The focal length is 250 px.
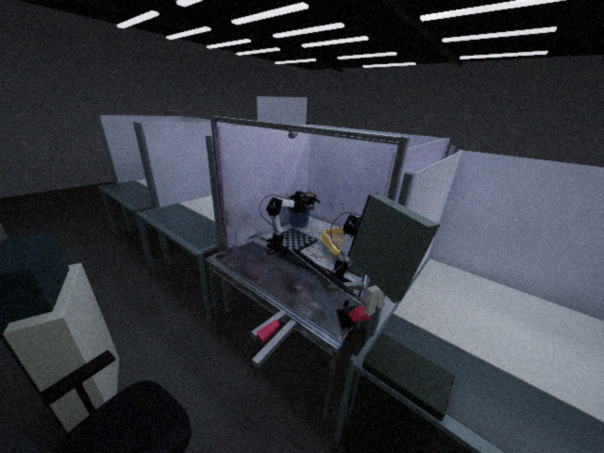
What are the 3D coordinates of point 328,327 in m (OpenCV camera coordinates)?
(0.150, 0.565, 1.376)

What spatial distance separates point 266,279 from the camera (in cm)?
172.8

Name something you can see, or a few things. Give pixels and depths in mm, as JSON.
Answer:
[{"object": "blue trash bin", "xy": [302, 223], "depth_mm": 2447}]

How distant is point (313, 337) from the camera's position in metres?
1.402

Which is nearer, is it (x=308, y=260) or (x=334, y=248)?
(x=308, y=260)

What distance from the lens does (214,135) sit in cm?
169.8

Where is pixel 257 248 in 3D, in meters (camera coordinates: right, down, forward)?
(-0.381, 0.188, 2.097)

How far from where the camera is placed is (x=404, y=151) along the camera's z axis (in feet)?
3.120

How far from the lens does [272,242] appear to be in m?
2.119

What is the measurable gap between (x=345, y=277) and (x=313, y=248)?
1.469ft

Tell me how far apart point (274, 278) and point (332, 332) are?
576 millimetres

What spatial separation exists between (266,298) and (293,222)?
101.8 cm

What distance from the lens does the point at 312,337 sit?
140.1 centimetres

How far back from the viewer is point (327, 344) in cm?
130.4

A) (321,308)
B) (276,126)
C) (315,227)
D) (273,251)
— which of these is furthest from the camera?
(315,227)

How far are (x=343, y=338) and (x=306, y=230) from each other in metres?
1.265

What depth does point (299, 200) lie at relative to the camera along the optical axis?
2124 mm

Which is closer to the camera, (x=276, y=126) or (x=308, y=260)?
(x=308, y=260)
